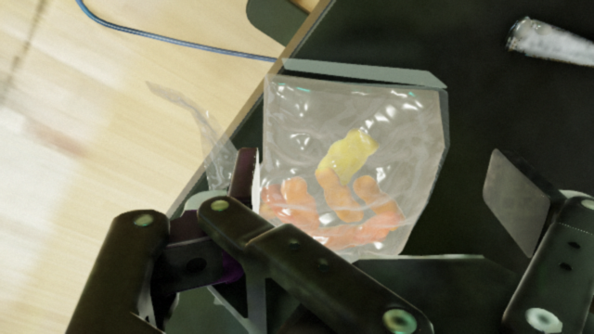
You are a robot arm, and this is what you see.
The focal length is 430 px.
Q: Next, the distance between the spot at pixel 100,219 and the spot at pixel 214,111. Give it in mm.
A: approx 510 mm
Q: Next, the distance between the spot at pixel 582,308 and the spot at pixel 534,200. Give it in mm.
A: approx 59 mm
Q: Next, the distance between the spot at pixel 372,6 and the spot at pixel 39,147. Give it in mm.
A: approx 1140 mm
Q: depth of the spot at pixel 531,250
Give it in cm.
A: Depth: 13.4 cm.
